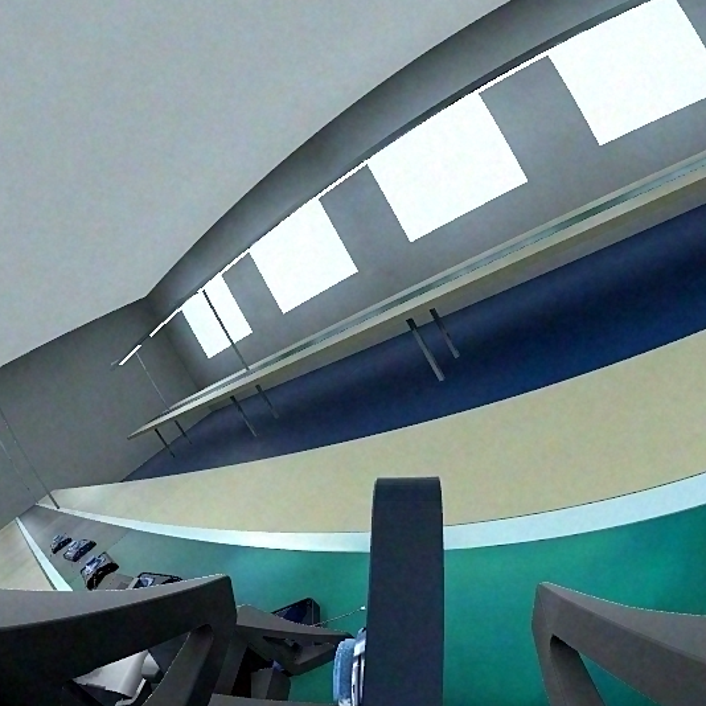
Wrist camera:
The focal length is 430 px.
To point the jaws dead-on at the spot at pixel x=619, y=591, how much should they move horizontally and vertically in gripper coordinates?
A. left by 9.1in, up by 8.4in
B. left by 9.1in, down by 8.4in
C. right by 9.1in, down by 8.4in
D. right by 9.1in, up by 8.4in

C. right by 9.1in, down by 8.4in

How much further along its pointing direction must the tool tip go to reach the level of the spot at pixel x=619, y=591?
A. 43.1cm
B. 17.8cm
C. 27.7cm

C. 27.7cm

